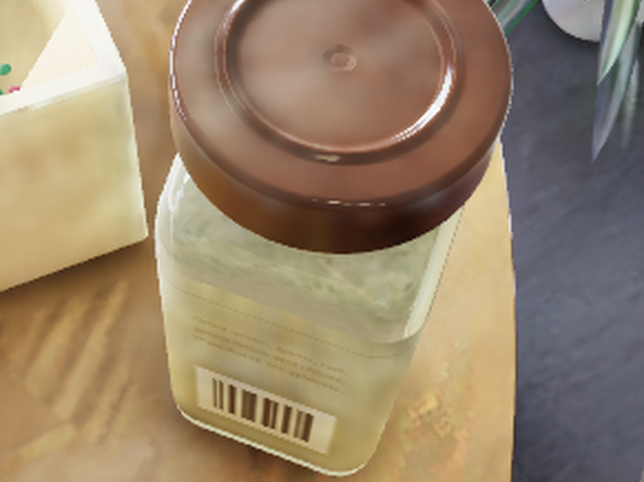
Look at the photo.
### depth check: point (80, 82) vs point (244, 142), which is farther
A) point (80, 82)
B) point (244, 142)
A) point (80, 82)

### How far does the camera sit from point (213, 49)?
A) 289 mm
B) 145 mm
B) 145 mm

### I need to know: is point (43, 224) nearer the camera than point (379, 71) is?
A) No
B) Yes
A) No

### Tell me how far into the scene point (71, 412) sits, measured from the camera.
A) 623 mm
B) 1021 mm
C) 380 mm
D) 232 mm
D) 232 mm

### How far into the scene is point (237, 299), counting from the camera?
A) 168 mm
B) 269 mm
A) 168 mm

